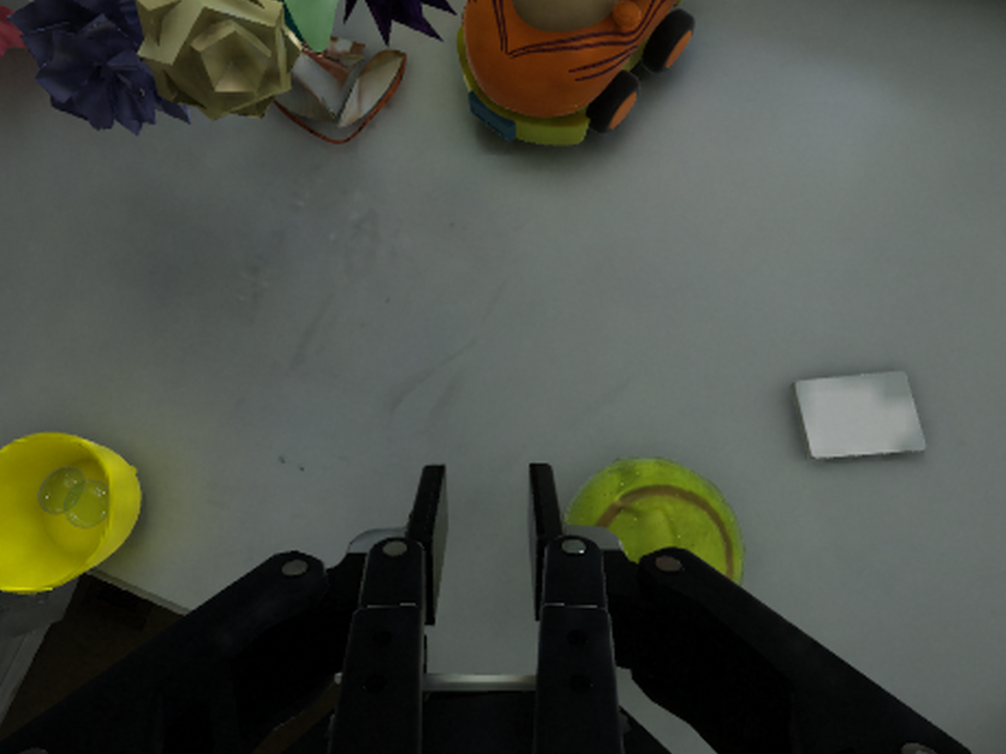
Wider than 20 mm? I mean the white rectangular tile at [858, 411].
yes
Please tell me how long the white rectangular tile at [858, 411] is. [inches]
2.0 in
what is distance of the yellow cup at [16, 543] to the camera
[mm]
254 mm
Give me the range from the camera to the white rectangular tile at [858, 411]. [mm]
271 mm
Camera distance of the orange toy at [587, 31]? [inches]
10.1 in
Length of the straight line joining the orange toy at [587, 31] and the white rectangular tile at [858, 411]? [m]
0.196 m
